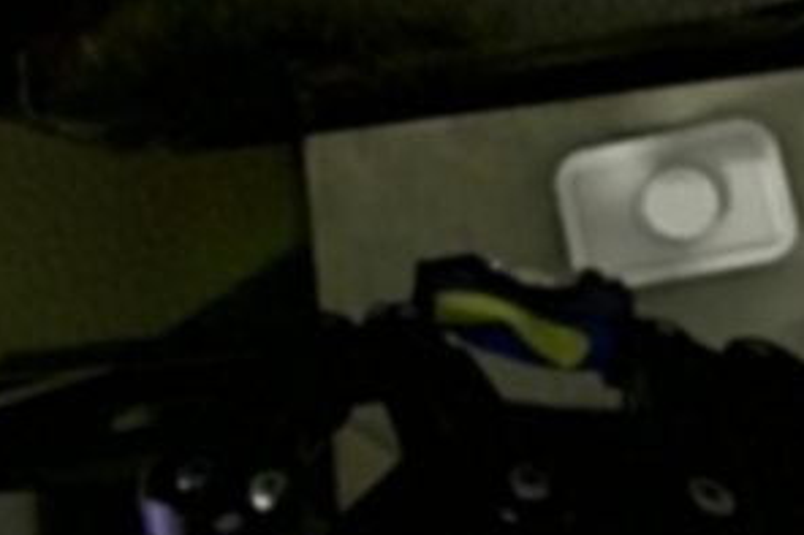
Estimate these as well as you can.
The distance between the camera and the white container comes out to 0.347 m.
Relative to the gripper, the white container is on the right.
